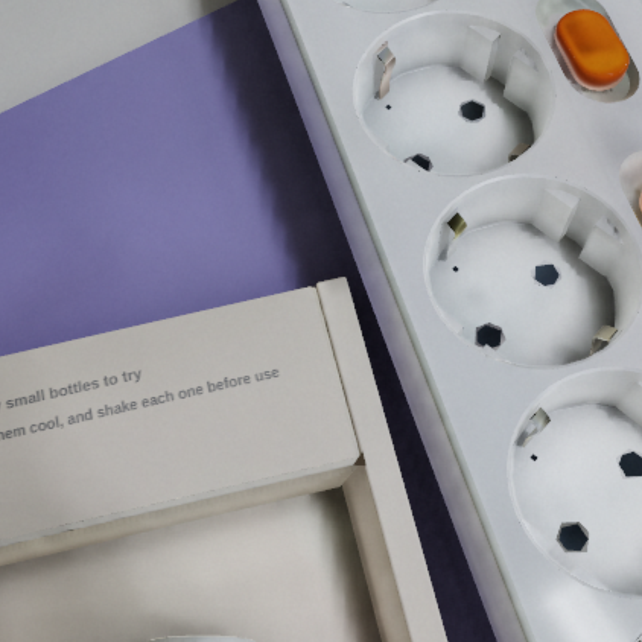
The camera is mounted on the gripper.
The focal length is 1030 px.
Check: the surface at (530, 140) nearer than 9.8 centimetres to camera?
no

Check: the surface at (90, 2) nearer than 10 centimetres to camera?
no

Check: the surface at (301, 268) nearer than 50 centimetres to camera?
yes

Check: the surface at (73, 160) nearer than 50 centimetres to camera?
yes

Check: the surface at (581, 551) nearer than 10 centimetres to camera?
no

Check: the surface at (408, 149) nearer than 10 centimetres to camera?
no

